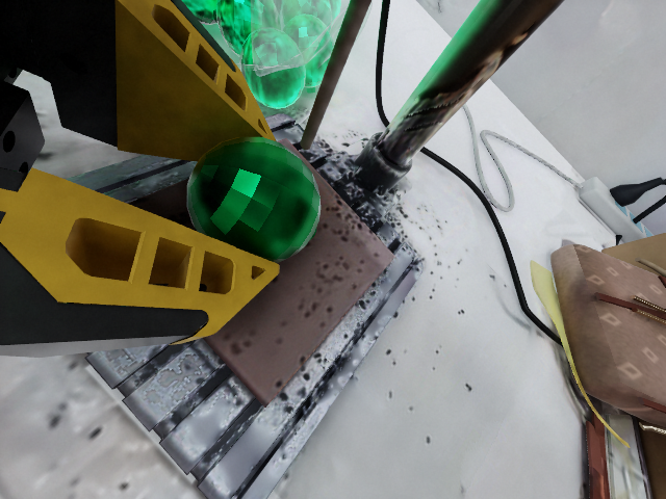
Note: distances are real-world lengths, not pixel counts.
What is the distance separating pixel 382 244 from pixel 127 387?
147 mm

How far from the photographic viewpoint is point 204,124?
0.289ft

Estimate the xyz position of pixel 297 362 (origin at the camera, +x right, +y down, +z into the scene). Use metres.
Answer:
(-0.017, 0.053, 0.108)

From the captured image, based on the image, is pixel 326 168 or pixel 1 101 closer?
pixel 1 101

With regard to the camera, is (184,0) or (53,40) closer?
(53,40)

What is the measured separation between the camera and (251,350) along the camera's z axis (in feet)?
0.334

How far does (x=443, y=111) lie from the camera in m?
0.133

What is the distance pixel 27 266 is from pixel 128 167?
0.118 metres

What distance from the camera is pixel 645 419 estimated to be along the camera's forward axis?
20.2 centimetres

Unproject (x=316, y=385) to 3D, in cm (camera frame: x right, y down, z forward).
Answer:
(-0.8, 7.1, 11.8)

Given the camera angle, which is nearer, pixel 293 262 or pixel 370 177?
pixel 293 262

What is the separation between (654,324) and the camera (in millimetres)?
224

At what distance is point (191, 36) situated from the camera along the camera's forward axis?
0.074 metres

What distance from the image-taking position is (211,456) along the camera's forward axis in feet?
0.313

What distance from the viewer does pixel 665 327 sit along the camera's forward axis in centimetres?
22.4

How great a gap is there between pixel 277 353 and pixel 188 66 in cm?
11.3

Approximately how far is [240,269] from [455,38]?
151 mm
